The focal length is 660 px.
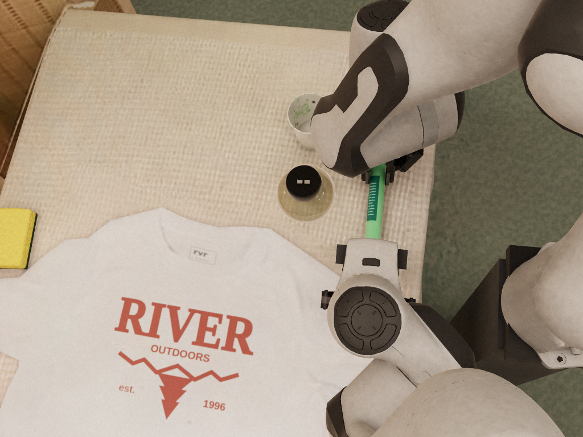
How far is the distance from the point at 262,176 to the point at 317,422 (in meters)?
0.404

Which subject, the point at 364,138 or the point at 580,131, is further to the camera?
the point at 364,138

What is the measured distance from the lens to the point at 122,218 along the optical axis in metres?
1.099

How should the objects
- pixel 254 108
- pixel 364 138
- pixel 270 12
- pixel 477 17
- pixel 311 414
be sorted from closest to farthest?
pixel 477 17, pixel 364 138, pixel 311 414, pixel 254 108, pixel 270 12

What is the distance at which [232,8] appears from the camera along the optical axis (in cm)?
207.8

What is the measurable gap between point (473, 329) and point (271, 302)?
418 mm

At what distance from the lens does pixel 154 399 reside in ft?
3.284

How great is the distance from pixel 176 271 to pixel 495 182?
1076 millimetres

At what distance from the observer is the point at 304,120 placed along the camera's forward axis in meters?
1.113

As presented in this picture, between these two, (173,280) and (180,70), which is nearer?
(173,280)

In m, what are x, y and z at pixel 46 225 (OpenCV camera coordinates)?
(-0.414, 0.011, 1.116)

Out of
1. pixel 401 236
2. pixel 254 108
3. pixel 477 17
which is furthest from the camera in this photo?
pixel 254 108

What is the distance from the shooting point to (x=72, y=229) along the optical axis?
43.69 inches

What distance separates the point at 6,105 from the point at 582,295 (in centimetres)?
100.3

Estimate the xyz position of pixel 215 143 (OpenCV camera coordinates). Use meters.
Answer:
(-0.131, -0.130, 1.135)

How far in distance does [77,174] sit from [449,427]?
891 mm

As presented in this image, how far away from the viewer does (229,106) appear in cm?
115.3

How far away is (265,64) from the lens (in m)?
1.174

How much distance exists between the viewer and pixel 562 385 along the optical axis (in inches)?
64.26

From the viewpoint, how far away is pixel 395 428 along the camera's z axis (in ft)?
1.655

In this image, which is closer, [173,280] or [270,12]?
[173,280]

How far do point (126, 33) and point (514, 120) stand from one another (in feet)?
3.736

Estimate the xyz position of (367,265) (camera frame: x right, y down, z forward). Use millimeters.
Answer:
(93, 58, 810)
